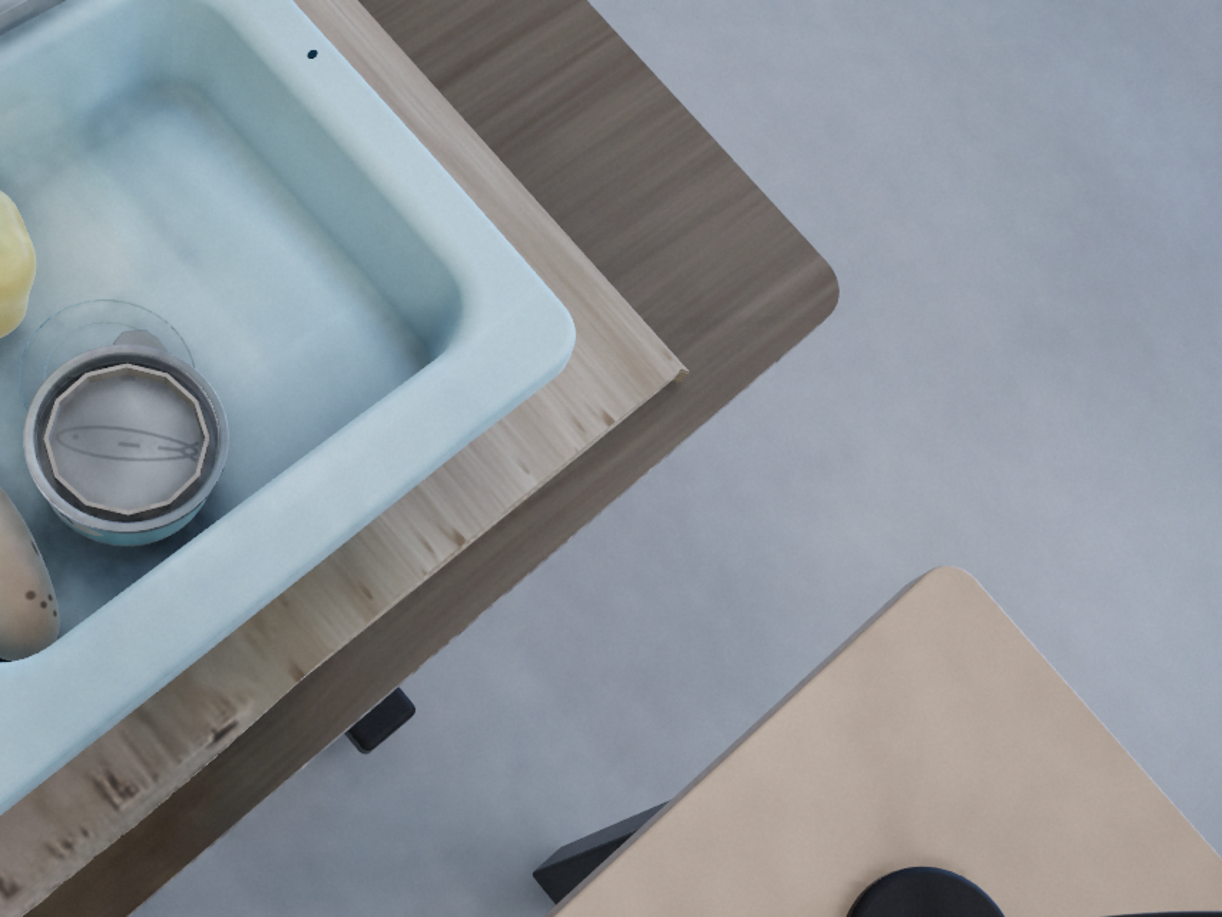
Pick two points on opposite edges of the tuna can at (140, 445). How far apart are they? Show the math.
Real size ≈ 5.2 cm
Edge pixels: (48, 422), (203, 461)
Apparent size = √((203 − 48)² + (461 − 422)²) = 160 px
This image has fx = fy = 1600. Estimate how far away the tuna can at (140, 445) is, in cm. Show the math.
Distance from the camera = focal length × real size / apparent size = 1600 × 5.2 / 160 = 52.0 cm
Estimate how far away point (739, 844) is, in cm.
60.4
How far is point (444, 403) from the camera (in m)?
0.531
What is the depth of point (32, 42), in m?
0.545
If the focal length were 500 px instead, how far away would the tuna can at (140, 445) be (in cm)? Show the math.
Distance from the camera = focal length × real size / apparent size = 500 × 5.2 / 160 = 16.2 cm
